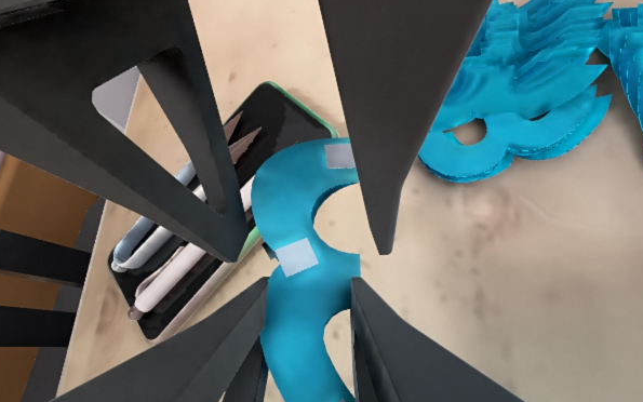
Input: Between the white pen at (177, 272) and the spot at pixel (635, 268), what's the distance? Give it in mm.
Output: 225 mm
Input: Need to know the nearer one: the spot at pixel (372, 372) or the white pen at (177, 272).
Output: the spot at pixel (372, 372)
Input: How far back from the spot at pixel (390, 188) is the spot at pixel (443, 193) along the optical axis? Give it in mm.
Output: 123 mm
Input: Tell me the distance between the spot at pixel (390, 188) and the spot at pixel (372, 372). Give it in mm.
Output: 33 mm
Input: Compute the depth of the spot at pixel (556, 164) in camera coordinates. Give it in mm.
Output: 178 mm
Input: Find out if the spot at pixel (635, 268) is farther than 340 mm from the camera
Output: no
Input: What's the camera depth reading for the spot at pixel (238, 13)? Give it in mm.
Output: 309 mm
